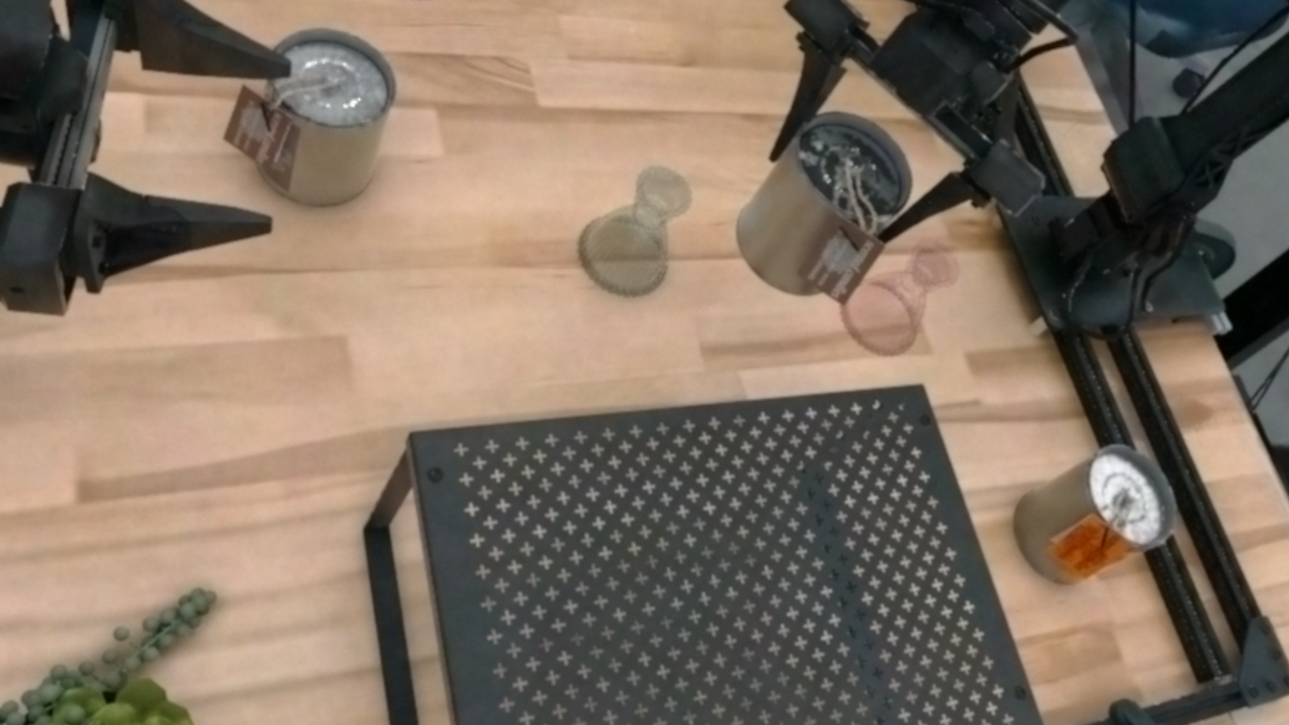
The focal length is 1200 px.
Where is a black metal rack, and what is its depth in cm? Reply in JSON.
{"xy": [462, 644], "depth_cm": 56.5}
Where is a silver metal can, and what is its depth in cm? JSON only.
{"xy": [760, 229], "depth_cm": 73.0}
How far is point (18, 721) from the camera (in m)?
0.53
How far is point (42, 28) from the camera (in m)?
0.46
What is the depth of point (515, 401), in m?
0.79
